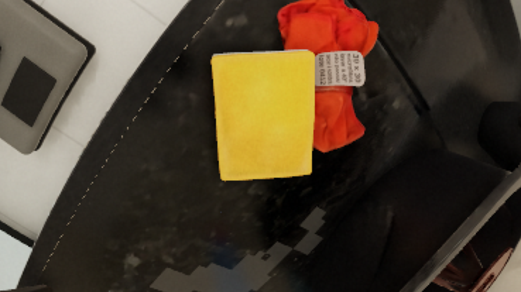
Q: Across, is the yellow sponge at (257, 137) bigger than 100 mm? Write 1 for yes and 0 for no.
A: 0
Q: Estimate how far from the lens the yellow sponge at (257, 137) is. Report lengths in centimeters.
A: 22.7 cm
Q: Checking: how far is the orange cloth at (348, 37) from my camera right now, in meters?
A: 0.215 m
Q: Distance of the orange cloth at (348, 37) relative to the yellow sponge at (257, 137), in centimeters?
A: 11.1 cm
